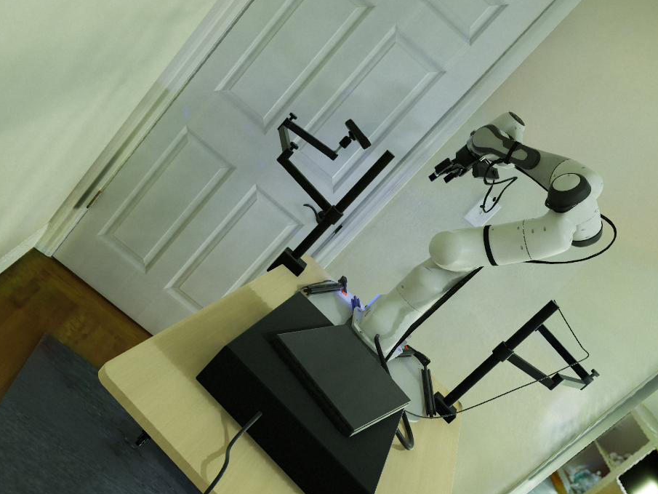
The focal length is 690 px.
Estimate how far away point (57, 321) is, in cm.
258.2
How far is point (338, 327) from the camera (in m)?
1.57
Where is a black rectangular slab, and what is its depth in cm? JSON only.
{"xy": [354, 375], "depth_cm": 142.1}
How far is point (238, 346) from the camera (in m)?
1.23
